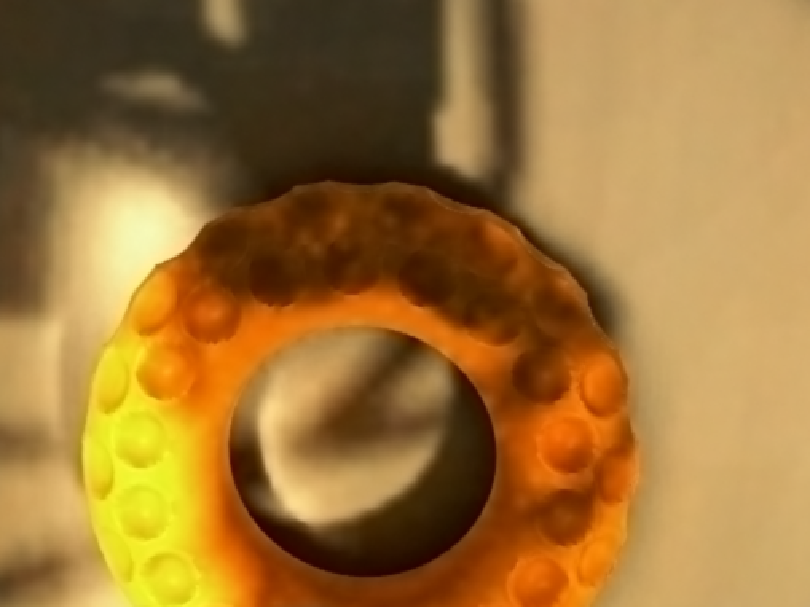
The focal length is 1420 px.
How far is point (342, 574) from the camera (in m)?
0.243
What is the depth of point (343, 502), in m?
0.242
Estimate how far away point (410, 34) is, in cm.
23.3
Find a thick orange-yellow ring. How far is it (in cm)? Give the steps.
Pixel: (222, 295)
Opposite edges: (92, 376), (626, 522)
Span in pixels = √((626 - 92)² + (522 - 376)²) = 554 px
Real span ≈ 8.6 cm
Depth = focal length · real span / span in pixels = 1420 · 8.6 / 554 = 22.0 cm
